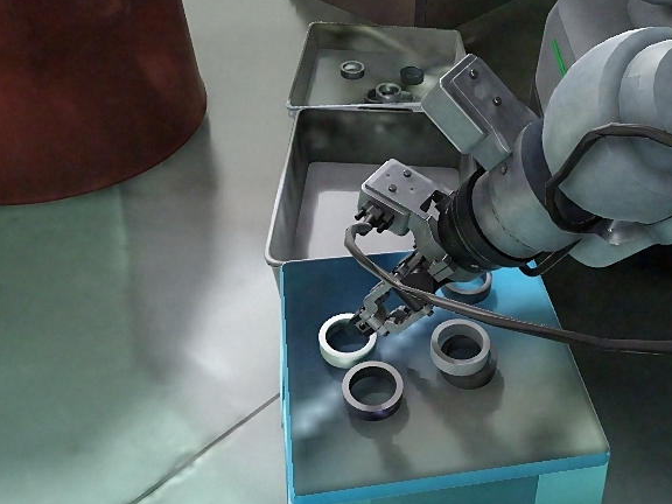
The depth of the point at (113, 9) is 1039 mm.
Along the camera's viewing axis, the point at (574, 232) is 350 mm out.
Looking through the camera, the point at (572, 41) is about 1040 mm away.
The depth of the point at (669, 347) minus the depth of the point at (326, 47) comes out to -1336 mm.
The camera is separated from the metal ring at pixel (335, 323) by 613 mm.
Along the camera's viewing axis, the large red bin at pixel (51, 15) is 974 mm out.
